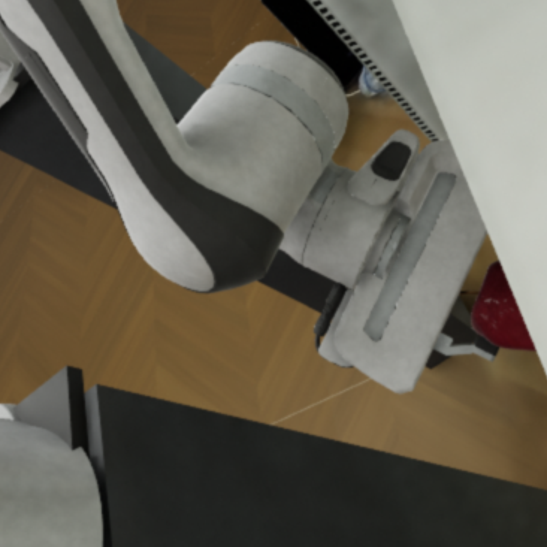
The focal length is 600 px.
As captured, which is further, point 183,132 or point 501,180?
point 183,132

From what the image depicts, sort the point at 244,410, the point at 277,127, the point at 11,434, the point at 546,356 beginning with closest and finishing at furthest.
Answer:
1. the point at 546,356
2. the point at 11,434
3. the point at 277,127
4. the point at 244,410

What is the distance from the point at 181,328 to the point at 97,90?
1.679 meters

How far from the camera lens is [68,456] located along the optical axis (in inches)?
12.33

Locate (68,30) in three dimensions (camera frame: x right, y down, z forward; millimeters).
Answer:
(-90, -108, 273)

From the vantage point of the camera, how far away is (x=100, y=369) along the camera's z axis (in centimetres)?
212.2

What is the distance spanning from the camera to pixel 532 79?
0.229 metres

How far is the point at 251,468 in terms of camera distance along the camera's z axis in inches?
15.82

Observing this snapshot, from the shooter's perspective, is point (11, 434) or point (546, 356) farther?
point (11, 434)

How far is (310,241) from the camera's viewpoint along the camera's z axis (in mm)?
455

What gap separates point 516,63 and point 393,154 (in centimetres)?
21.2

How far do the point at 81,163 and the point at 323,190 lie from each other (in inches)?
13.12

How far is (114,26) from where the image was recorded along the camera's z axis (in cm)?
28.5

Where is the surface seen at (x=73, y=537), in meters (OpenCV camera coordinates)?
(-0.086, 0.115, 0.284)

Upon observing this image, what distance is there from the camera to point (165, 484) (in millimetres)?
337

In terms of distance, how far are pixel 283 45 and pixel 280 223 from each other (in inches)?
4.72

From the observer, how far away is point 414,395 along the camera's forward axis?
1.356 metres

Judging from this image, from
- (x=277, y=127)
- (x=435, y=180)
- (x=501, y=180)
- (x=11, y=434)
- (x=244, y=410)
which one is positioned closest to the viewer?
(x=501, y=180)

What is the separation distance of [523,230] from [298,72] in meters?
0.218

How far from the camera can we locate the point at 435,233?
0.454m

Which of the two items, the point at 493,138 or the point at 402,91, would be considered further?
the point at 402,91

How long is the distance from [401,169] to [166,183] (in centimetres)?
19.8

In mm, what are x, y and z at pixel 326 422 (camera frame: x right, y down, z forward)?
(133, 359, 1483)
